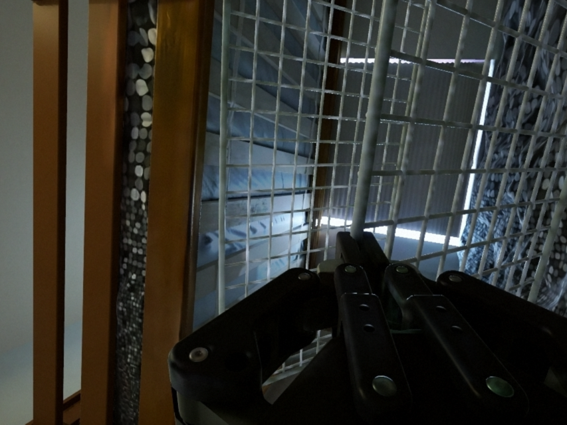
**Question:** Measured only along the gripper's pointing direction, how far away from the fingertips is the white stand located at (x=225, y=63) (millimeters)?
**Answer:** 165 millimeters forward.

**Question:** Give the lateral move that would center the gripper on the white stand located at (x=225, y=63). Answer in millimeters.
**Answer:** 89 millimeters left.

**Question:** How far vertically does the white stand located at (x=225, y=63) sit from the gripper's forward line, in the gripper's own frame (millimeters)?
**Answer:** Shift 101 millimeters up to line up.

